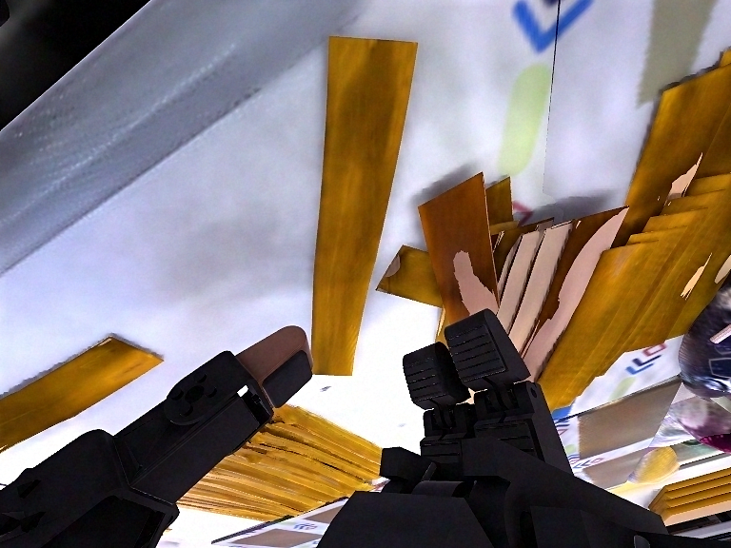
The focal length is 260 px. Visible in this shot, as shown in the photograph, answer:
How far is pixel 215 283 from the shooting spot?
146 mm

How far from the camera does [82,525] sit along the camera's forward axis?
0.239ft

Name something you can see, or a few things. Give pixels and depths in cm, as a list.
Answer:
- golden-brown strips [238, 510]: 33.7 cm
- yellow fabric strip [362, 91]: 10.0 cm

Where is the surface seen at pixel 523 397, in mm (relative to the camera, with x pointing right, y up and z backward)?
(63, -49, -105)

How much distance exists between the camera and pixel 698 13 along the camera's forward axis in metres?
0.10

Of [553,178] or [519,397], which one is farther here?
[553,178]

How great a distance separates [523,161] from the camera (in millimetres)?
128

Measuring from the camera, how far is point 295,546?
503 millimetres

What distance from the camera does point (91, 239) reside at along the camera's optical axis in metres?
0.12

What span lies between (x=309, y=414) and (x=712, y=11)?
32.1 centimetres

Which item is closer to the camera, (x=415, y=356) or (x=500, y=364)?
(x=500, y=364)

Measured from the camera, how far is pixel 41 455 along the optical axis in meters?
0.22

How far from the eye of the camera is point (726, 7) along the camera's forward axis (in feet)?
0.33

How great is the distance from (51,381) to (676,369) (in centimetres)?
53.2

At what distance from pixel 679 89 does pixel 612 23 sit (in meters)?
0.05

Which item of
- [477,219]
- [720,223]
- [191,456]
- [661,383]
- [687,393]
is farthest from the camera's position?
[687,393]

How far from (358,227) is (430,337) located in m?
0.11

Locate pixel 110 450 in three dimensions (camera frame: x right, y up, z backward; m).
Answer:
(-0.080, -0.055, -0.082)
